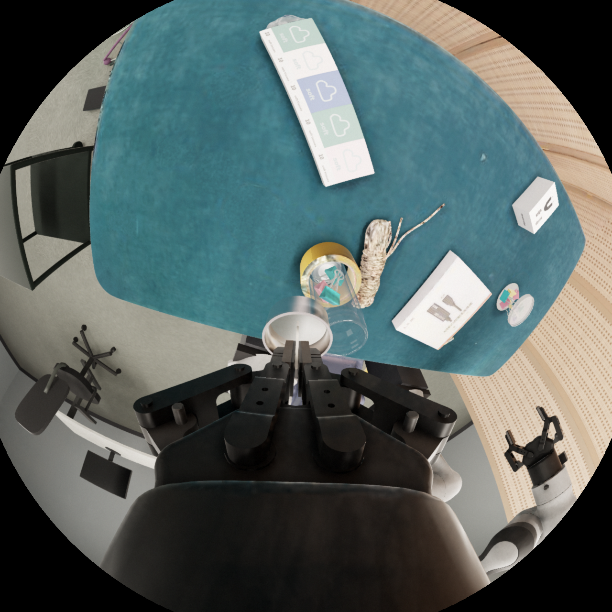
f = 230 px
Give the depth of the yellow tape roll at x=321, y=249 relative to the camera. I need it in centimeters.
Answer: Roughly 36.4cm.
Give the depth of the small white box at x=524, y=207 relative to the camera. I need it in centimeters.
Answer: Roughly 29.3cm.
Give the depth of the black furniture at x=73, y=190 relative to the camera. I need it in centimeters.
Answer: Roughly 49.5cm.
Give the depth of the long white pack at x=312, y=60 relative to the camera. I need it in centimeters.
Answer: Roughly 18.4cm.
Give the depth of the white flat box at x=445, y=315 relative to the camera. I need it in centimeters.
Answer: Roughly 45.8cm.
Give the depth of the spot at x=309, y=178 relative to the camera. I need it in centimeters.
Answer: Roughly 32.0cm.
